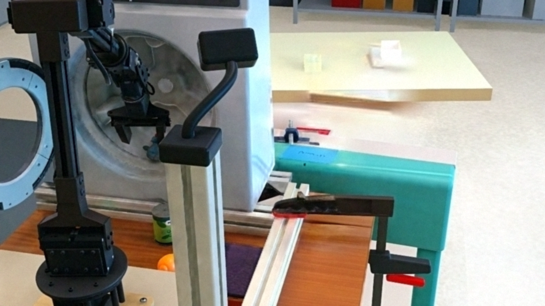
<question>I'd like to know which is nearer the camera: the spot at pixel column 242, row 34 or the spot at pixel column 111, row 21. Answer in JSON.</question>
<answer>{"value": "spot at pixel column 242, row 34"}</answer>
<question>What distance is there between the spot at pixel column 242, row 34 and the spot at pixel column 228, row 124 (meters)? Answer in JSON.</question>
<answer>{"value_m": 0.438}</answer>
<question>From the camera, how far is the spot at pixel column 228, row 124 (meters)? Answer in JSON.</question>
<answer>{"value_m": 1.031}</answer>
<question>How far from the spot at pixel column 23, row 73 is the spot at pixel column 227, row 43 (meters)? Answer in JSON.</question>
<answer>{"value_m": 0.500}</answer>
